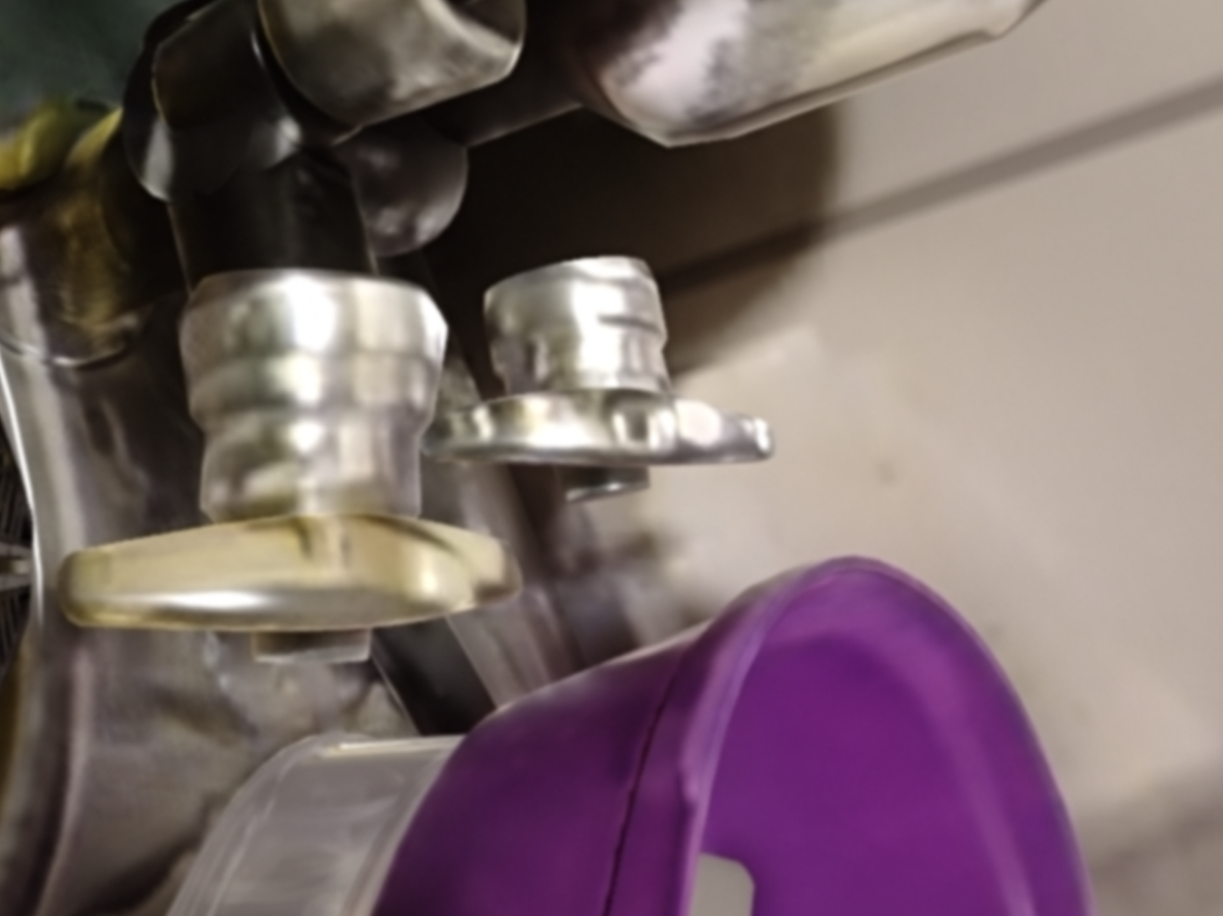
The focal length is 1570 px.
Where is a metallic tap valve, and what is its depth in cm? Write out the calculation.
Pixel: (260, 562)
Endpoints: (287, 516), (291, 631)
Size in the image = √((291 - 287)² + (631 - 516)²) = 115 px
Actual size ≈ 1.4 cm
Depth = focal length × actual size / size in the image = 1570 × 1.4 / 115 = 19.1 cm
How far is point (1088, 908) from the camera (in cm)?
30.0
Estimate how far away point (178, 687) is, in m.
0.296
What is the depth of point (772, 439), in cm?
28.5
